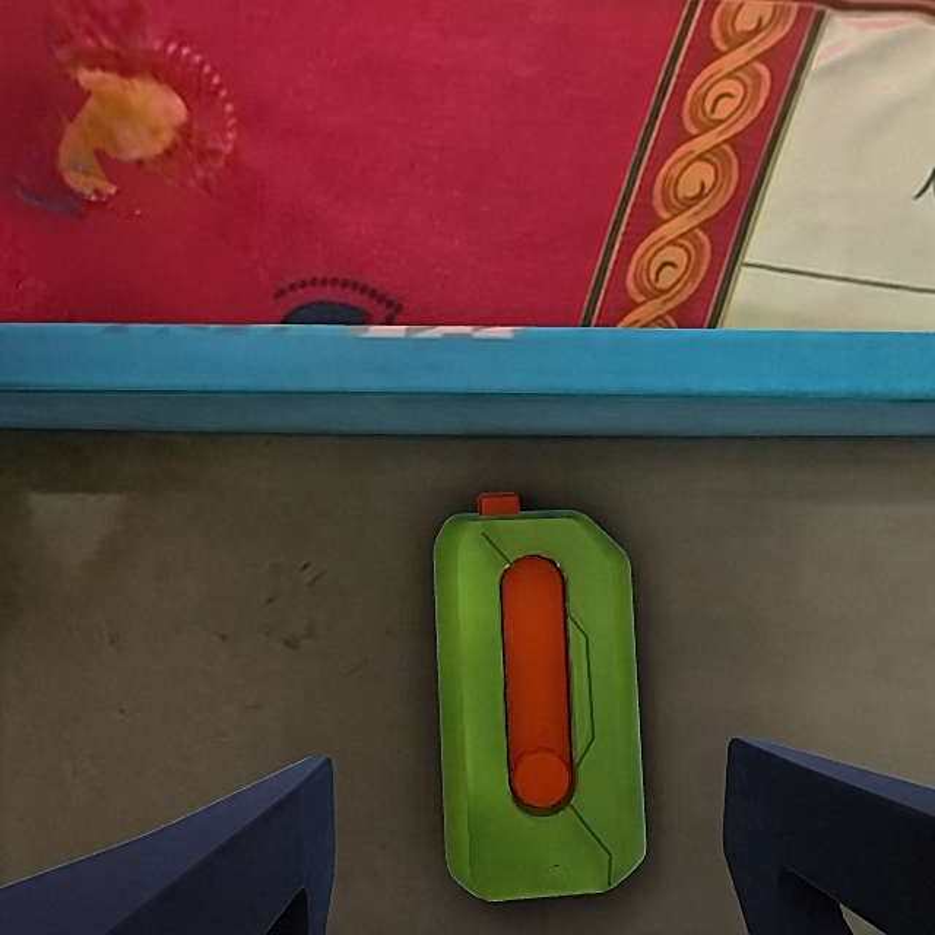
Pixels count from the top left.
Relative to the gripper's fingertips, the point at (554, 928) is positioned 0.011 metres right, 0.067 metres down and 0.057 metres forward.
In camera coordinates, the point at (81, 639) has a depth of 0.154 metres.
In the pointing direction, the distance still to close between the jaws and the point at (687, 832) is 0.061 metres.
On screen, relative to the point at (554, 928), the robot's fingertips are higher.
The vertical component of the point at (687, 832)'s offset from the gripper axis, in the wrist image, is 0.048 metres down.
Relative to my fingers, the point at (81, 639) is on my left.
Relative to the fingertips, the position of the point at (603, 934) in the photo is lower.
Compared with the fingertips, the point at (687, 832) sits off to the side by 0.039 metres right.
